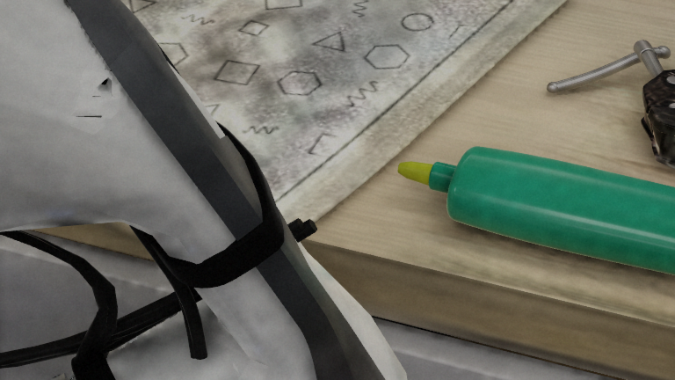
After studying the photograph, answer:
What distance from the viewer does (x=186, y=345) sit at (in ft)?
1.920

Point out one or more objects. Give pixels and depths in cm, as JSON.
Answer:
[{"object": "green plastic bottle", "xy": [561, 208], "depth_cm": 72.4}]

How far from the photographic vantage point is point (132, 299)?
0.814 meters

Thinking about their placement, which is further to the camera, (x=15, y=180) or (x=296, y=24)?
(x=296, y=24)

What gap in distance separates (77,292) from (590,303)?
26.8cm

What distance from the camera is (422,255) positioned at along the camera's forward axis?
74.3 centimetres

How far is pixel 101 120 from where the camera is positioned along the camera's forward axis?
45.9 centimetres

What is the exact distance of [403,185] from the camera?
2.573 feet

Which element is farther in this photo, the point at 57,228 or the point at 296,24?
the point at 296,24

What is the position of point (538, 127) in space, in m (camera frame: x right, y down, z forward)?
(0.101, -0.032, 0.819)

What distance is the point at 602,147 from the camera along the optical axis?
2.639ft

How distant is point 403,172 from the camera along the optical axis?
0.763m

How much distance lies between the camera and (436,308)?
2.459 feet

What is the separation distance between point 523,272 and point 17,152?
34.0 cm

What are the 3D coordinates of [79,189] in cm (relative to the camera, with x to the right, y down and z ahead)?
(-7.4, 0.0, 46.5)

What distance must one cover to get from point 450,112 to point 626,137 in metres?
0.090
